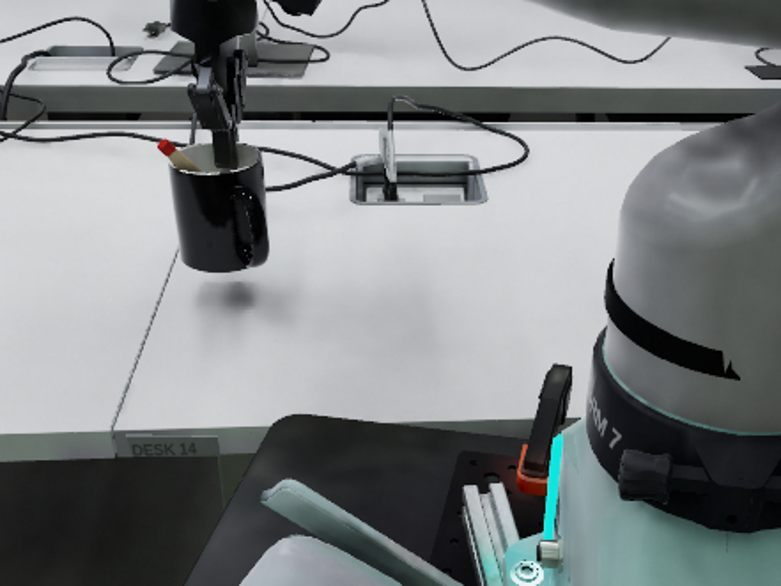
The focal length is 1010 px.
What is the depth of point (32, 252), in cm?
102.2
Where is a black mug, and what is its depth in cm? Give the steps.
Position in the image: (229, 213)
Endpoints: (173, 211), (267, 202)
Apparent size = √((267 - 173)² + (211 - 202)²) = 94 px
Physical size ≈ 8.2 cm
Distance = focal length × physical size / apparent size = 1010 × 8.2 / 94 = 88.1 cm
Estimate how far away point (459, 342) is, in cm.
90.1
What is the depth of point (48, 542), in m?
1.693
